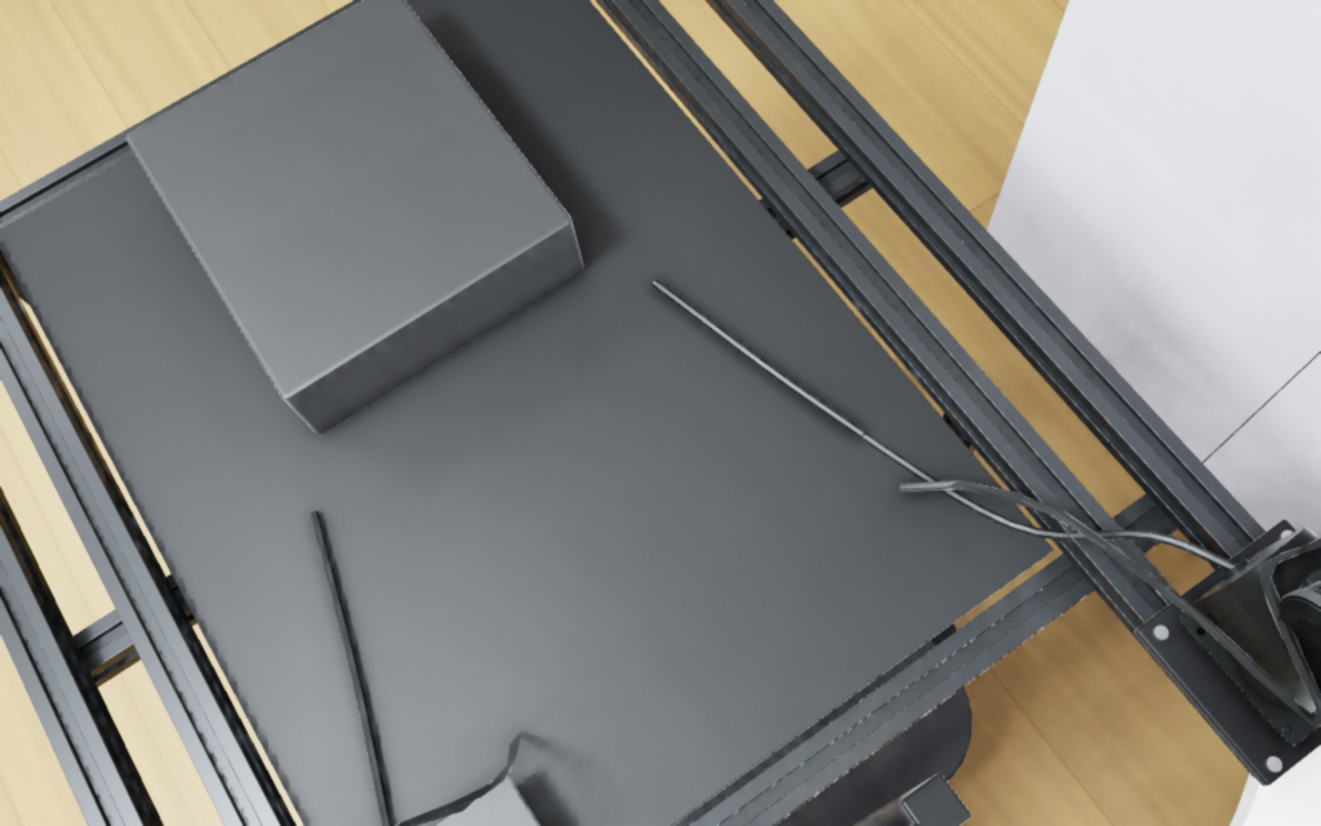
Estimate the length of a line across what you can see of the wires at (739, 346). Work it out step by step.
Real size ≈ 19.0 cm
Opposite edges: (652, 283), (862, 435)
Apparent size = √((862 - 652)² + (435 - 283)²) = 259 px
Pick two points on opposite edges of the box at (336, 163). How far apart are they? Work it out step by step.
Real size ≈ 26.9 cm
Opposite edges: (268, 54), (453, 351)
Apparent size = √((453 - 268)² + (351 - 54)²) = 350 px
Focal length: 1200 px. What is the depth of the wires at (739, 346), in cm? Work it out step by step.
Distance = focal length × real size / apparent size = 1200 × 19.0 / 259 = 88.0 cm
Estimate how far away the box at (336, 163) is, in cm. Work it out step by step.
Distance = focal length × real size / apparent size = 1200 × 26.9 / 350 = 92.2 cm
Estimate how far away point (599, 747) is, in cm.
76.9
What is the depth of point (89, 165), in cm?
97.4
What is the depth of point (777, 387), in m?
0.851
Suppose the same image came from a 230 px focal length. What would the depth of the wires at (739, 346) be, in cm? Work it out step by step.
Distance = focal length × real size / apparent size = 230 × 19.0 / 259 = 16.9 cm
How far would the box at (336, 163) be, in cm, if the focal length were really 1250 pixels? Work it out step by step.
Distance = focal length × real size / apparent size = 1250 × 26.9 / 350 = 96.1 cm
